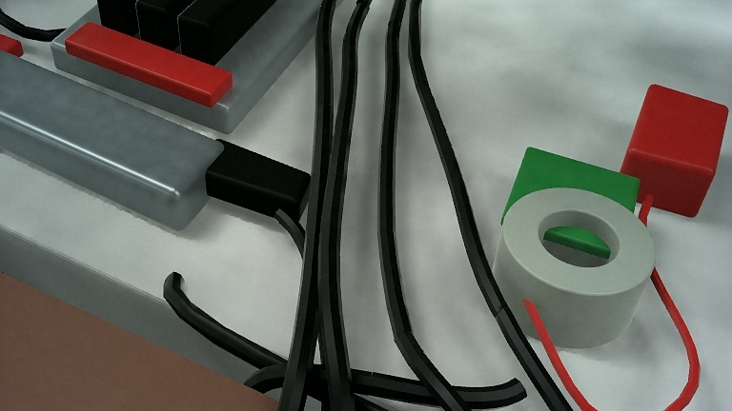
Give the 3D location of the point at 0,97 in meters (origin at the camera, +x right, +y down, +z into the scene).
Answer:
(-0.114, -0.034, 0.258)

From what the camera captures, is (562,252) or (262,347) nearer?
(262,347)

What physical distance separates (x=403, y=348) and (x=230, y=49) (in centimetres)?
14.1

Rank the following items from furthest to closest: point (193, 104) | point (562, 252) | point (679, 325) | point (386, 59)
point (386, 59) → point (193, 104) → point (562, 252) → point (679, 325)

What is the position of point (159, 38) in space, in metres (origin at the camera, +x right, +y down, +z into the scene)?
(-0.071, -0.057, 0.284)

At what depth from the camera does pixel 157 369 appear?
19.9 cm

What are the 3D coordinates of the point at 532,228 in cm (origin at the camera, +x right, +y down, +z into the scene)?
(4.4, 0.6, 21.8)

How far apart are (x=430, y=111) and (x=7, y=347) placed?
144 millimetres

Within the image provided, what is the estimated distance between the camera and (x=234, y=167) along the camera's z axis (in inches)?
9.55

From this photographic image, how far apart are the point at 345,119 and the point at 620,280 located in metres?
0.10

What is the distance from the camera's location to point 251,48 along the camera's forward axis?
29.4 centimetres

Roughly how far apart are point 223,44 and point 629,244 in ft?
0.49

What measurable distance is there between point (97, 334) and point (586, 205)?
0.13 m

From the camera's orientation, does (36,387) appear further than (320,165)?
No

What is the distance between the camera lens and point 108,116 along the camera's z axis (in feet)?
0.83

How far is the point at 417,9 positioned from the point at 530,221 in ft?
0.45

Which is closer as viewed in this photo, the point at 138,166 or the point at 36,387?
the point at 36,387

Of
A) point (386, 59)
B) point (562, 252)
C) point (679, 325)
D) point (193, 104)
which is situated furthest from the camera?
point (386, 59)

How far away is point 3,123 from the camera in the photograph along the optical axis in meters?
0.25

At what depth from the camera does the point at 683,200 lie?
0.832 ft

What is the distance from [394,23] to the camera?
1.026 ft

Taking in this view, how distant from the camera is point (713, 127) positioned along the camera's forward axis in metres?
0.26

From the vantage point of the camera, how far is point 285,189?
23.7cm
